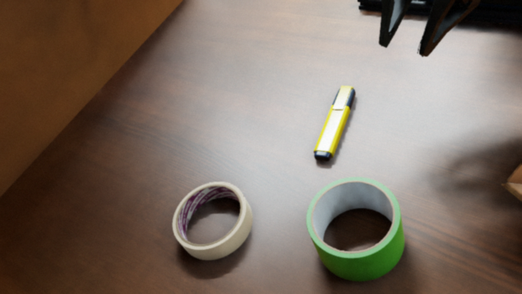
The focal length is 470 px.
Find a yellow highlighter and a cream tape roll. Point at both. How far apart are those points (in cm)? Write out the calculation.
Yellow highlighter: pixel (335, 128), depth ≈ 57.0 cm
Cream tape roll: pixel (233, 192), depth ≈ 54.2 cm
Gap across the image ≈ 14.4 cm
Depth gap = 57.0 - 54.2 = 2.8 cm
Total distance = √(gap across the image² + depth gap²) = √(14.4² + 2.8²) = 14.7 cm
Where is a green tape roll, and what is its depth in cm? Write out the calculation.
Position in the image: (370, 258)
Opposite edges: (336, 180), (380, 276)
Size in the image = √((380 - 336)² + (276 - 180)²) = 106 px
Physical size ≈ 10.1 cm
Depth = focal length · physical size / size in the image = 470 · 10.1 / 106 = 44.8 cm
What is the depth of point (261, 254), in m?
0.506
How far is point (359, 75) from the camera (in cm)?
63.6
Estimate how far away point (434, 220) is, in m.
0.471
